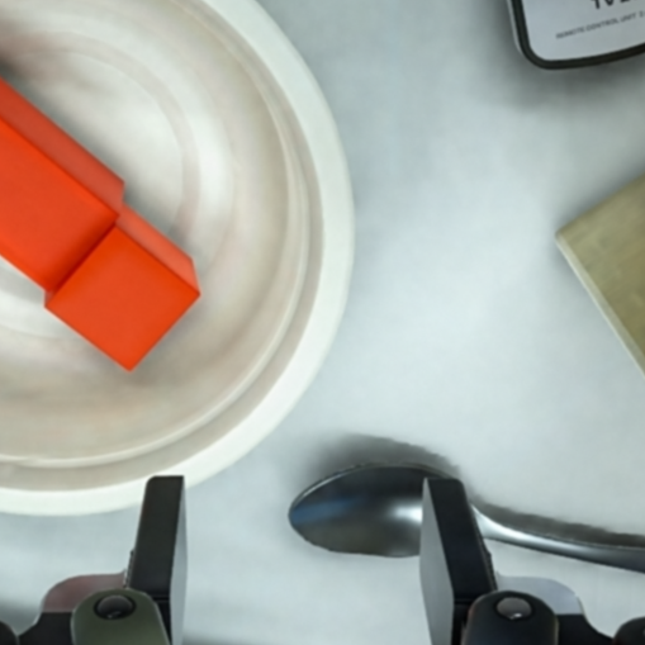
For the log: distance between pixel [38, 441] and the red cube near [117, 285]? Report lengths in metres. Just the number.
0.050
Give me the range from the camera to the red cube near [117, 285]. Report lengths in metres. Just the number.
0.320
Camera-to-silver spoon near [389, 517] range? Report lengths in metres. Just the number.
0.394
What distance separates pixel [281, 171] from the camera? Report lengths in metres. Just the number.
0.327
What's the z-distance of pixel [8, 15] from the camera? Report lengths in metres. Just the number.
0.323
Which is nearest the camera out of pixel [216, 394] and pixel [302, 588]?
pixel [216, 394]
